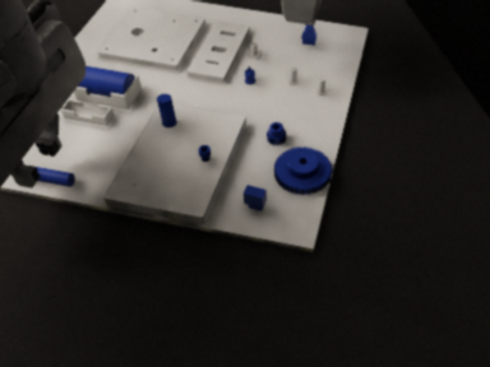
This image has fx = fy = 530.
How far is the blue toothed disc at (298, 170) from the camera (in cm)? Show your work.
True span ≈ 6.2 cm
Endpoints: (274, 170), (331, 170)
Span in pixels = 331 − 274 = 57 px
Distance = focal length × true span ÷ span in pixels = 530 × 6.2 ÷ 57 = 57.6 cm
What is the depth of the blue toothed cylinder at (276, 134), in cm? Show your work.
True span ≈ 2.8 cm
Endpoints: (276, 122), (276, 146)
Span in pixels = 146 − 122 = 24 px
Distance = focal length × true span ÷ span in pixels = 530 × 2.8 ÷ 24 = 61.8 cm
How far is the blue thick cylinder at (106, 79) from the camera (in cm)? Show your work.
True span ≈ 3.0 cm
Endpoints: (104, 95), (108, 70)
Span in pixels = √((108 − 104)² + (95 − 70)²) = 25 px
Distance = focal length × true span ÷ span in pixels = 530 × 3.0 ÷ 25 = 63.6 cm
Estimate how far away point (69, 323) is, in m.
0.47
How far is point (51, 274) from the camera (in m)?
0.50
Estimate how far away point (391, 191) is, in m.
0.58
